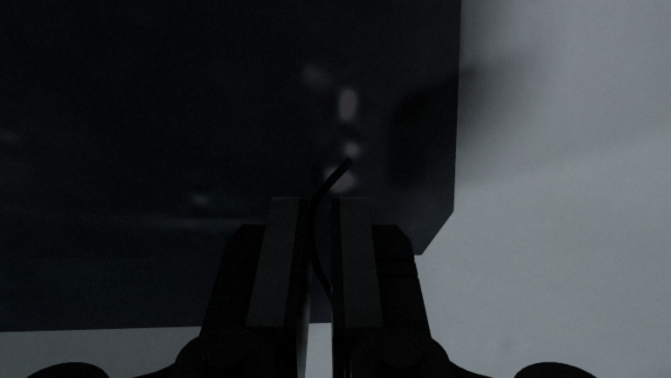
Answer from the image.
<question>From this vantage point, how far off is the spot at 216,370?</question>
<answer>It's roughly 7.4cm from the lens.</answer>
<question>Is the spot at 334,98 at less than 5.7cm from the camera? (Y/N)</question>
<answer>N</answer>
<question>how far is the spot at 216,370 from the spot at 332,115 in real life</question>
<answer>Best guess: 6.9cm.</answer>
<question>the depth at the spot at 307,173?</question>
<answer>Close to 13.9cm.</answer>
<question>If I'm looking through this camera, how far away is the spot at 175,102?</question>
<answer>It's roughly 13.2cm from the lens.</answer>
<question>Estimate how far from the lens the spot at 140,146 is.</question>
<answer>Roughly 13.7cm.</answer>
